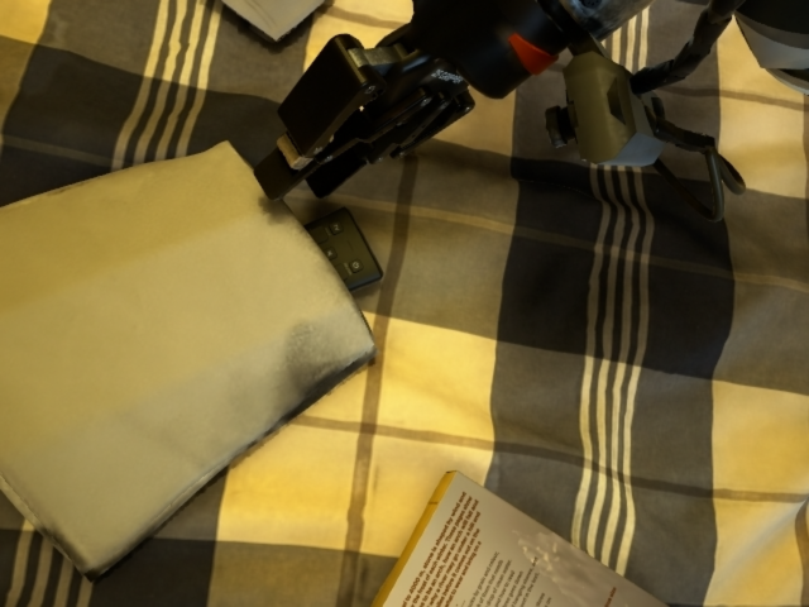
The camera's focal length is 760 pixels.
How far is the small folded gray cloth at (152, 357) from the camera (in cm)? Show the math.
Real size ≈ 19.0 cm
Edges: (25, 198), (233, 459)
Size in pixels = √((233 - 25)² + (459 - 198)²) = 334 px
Depth = focal length × real size / size in pixels = 760 × 19.0 / 334 = 43.2 cm
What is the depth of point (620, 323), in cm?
51.5
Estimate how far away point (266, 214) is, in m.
0.440
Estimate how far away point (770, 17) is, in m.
0.222
